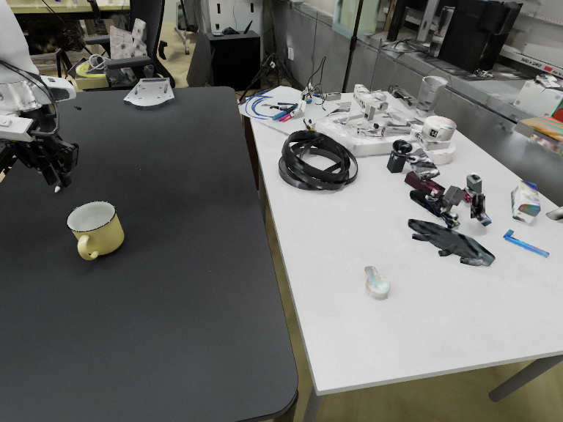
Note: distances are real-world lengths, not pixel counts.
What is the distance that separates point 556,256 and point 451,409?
729 mm

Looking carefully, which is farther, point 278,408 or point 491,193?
point 491,193

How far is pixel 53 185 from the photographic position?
0.868 m

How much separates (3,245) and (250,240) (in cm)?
55.5

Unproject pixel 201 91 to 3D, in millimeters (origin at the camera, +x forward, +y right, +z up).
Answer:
(1369, -346, 521)

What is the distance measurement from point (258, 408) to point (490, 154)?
57.46 inches

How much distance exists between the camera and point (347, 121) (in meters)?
1.147

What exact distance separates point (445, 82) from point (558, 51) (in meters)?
0.633

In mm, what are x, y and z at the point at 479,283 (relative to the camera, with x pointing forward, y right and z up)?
(710, 447, -164)

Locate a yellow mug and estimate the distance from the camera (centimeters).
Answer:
(103, 230), 65.6 centimeters

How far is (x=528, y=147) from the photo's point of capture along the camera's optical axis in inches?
49.78

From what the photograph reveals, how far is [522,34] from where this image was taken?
1510 mm

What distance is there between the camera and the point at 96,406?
1.597ft

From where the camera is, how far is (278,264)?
1.618 meters

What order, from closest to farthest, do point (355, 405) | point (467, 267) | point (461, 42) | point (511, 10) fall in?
point (467, 267), point (355, 405), point (511, 10), point (461, 42)

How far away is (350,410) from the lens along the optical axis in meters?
1.145

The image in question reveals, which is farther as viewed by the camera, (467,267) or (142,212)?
(142,212)

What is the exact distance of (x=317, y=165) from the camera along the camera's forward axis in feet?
3.382

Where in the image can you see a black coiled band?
(324,153)

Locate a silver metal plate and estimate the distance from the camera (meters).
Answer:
[155, 94], 1.278 meters
